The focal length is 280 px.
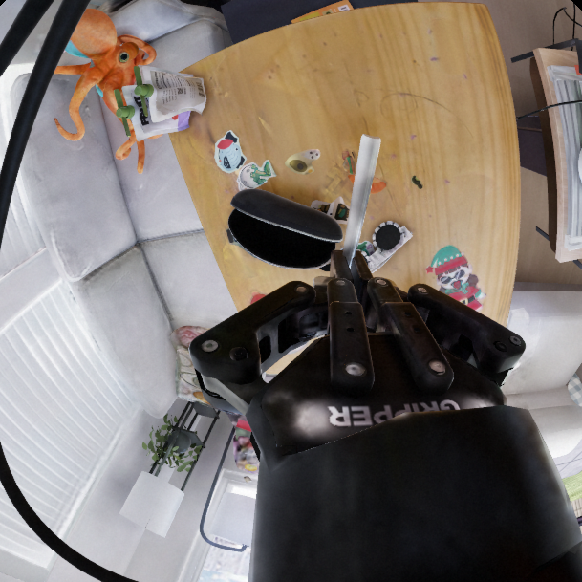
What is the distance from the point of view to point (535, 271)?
117.0cm

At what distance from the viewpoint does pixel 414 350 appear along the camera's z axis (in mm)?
79

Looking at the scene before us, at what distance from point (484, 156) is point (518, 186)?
0.073 metres

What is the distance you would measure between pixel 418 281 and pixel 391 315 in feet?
1.183

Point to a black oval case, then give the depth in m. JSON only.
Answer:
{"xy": [302, 228], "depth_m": 0.334}

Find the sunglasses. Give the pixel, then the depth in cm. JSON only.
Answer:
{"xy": [387, 233], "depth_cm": 37.5}

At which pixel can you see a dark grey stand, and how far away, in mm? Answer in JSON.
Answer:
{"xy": [194, 441], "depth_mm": 1663}

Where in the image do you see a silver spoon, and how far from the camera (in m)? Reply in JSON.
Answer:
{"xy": [368, 158], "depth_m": 0.106}

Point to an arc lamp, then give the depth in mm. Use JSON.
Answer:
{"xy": [237, 515], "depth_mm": 1023}

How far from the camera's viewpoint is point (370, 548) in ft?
0.079

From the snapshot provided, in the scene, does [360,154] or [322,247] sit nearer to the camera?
[360,154]

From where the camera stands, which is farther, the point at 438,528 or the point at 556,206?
the point at 556,206

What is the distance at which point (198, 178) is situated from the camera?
403 millimetres

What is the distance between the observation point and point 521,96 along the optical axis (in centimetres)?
75.7

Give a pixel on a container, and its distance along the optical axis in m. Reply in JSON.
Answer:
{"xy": [166, 82], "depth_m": 0.260}

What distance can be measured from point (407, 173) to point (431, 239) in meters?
0.104

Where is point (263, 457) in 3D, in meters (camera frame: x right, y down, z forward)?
(-0.006, 0.039, 0.058)

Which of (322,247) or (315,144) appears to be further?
(322,247)

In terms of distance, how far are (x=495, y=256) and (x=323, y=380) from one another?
425mm

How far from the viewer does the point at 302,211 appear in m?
0.336

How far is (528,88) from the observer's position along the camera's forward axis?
28.40 inches

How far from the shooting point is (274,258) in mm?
418

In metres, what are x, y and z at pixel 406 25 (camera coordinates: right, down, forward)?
(0.146, -0.336, 0.221)
